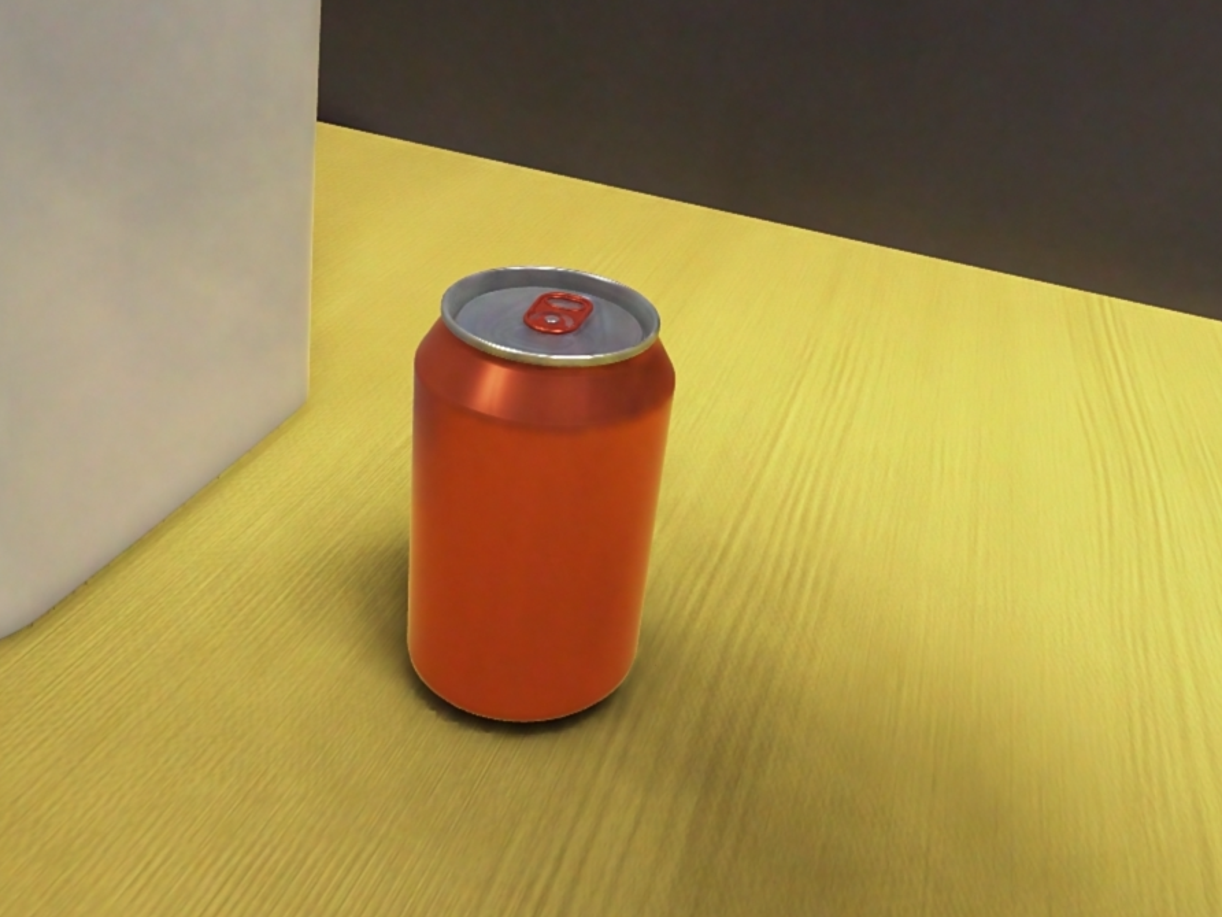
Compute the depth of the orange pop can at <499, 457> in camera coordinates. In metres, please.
I'd say 0.266 metres.

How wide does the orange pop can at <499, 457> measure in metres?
Just about 0.063 metres.

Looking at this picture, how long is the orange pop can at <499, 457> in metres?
around 0.122 metres

